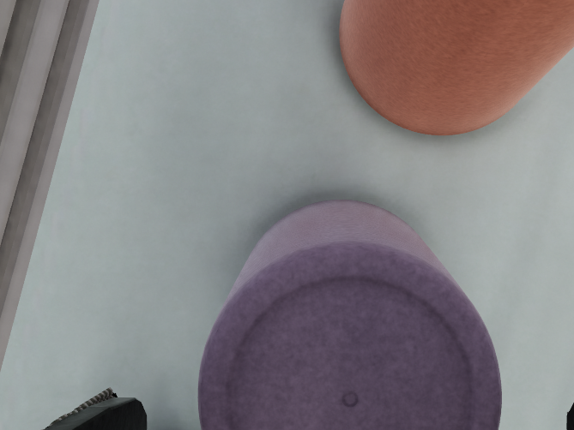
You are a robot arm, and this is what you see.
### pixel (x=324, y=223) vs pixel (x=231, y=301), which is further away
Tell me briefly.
Looks like pixel (x=324, y=223).

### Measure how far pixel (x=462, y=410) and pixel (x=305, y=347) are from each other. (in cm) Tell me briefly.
approx 3.3 centimeters

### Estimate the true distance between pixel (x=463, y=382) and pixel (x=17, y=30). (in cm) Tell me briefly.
28.4 centimeters

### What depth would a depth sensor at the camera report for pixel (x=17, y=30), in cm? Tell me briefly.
Roughly 29.7 centimeters from the viewpoint.

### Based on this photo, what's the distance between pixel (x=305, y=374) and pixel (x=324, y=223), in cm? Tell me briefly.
~4.8 centimeters

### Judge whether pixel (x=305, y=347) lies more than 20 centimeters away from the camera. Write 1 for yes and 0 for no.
0

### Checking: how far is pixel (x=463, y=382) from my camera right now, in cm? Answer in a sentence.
It's roughly 10.8 centimeters from the lens.

